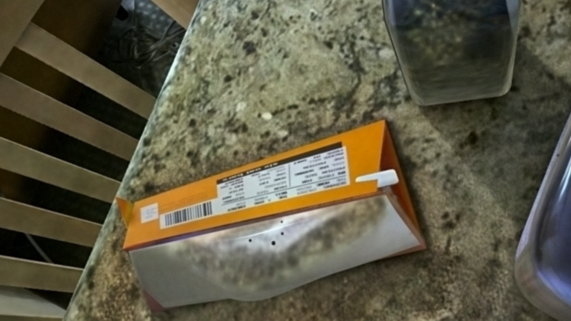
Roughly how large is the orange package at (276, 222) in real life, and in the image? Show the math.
Real span: about 15.6 cm
Endpoints: (132, 264), (407, 185)
Span in pixels = sqrt((407 - 132)^2 + (264 - 185)^2) = 286 px
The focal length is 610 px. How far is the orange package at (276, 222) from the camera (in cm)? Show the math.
Distance from the camera = focal length * real span / span in pixels = 610 * 15.6 / 286 = 33.3 cm
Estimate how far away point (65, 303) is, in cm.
138.2
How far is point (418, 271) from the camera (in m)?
0.329
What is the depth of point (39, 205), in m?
1.579
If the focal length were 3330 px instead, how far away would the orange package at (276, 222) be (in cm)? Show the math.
Distance from the camera = focal length * real span / span in pixels = 3330 * 15.6 / 286 = 181.6 cm
